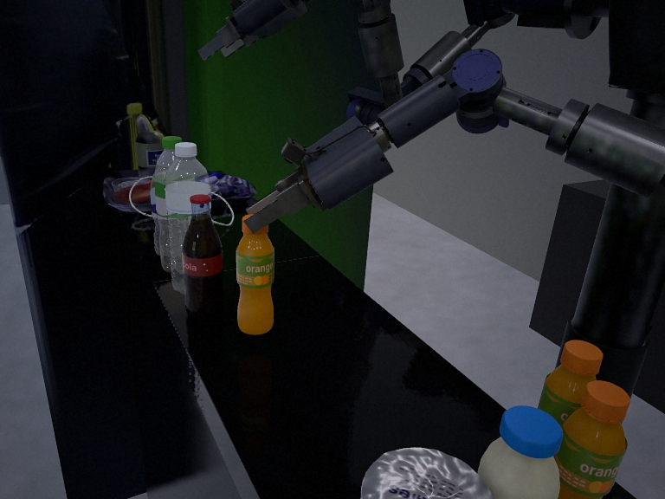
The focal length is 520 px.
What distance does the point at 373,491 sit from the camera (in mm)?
371

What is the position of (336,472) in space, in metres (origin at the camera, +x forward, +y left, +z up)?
(0.525, -0.004, -0.224)

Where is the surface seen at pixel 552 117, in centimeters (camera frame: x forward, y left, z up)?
(58.9, -24.8, 14.8)

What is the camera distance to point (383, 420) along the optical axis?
0.599m

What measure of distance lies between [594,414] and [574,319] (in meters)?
0.784

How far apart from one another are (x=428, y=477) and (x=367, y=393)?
256 millimetres

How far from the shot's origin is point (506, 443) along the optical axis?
37.3cm

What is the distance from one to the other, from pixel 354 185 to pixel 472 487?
312 mm

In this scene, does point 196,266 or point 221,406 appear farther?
point 196,266

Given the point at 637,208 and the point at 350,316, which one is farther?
the point at 637,208

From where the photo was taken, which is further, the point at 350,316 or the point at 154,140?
the point at 154,140

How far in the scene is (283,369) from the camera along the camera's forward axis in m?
0.676

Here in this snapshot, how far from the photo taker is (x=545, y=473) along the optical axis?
370 millimetres

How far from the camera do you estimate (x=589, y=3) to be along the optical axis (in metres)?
0.997

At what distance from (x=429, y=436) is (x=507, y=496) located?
0.210m

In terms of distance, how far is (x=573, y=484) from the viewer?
42.7 cm

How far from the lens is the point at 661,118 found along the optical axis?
0.892 meters
